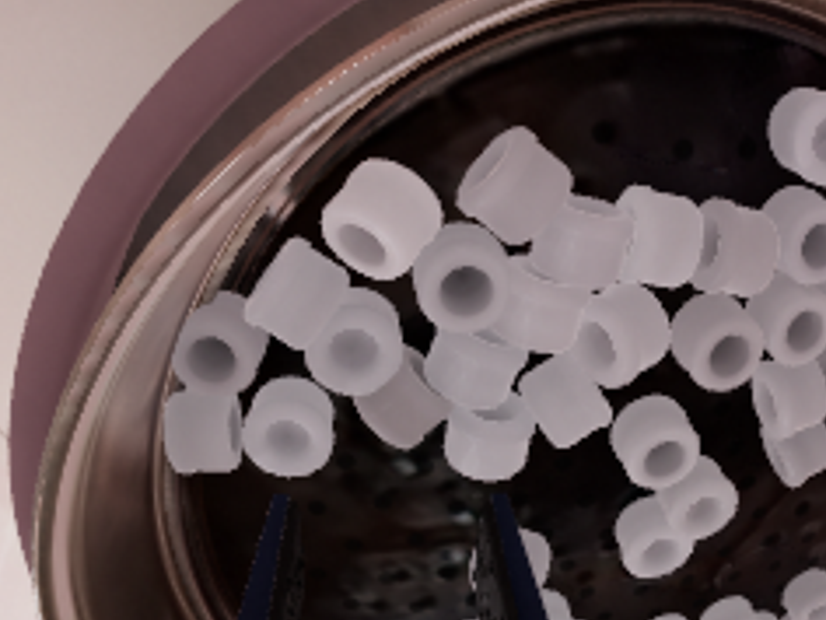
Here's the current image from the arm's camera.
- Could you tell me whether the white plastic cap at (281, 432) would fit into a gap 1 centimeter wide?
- nope
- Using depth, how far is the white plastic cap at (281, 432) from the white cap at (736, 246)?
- about 12.4 centimeters
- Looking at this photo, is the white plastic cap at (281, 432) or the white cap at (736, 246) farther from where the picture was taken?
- the white plastic cap
